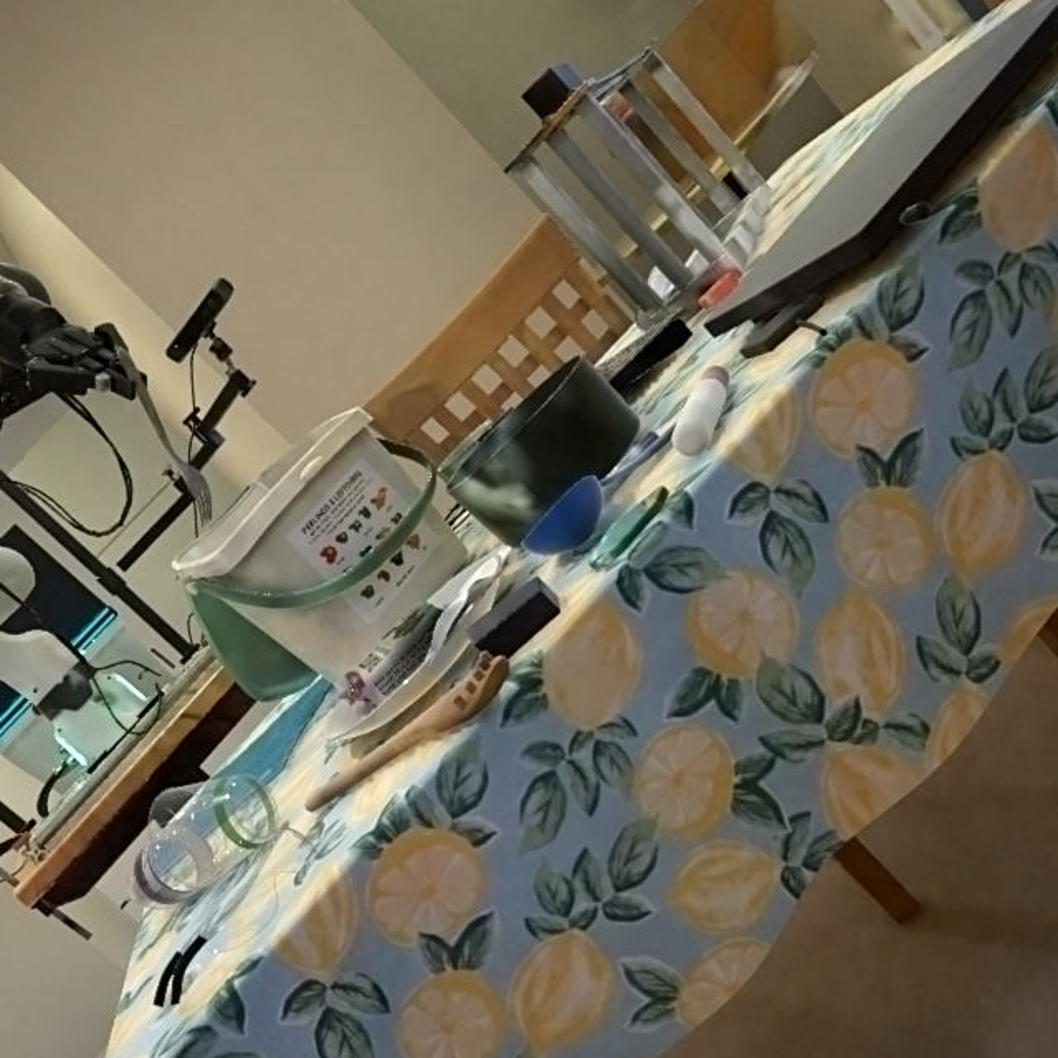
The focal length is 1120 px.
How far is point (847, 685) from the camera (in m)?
0.78
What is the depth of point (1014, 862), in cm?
137.8
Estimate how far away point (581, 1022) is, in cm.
78.3
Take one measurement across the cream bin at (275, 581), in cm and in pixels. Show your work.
Physical span ≈ 33.1 cm
Opposite edges: (221, 662), (427, 456)
Span in pixels = √((427 − 221)² + (662 − 456)²) = 291 px
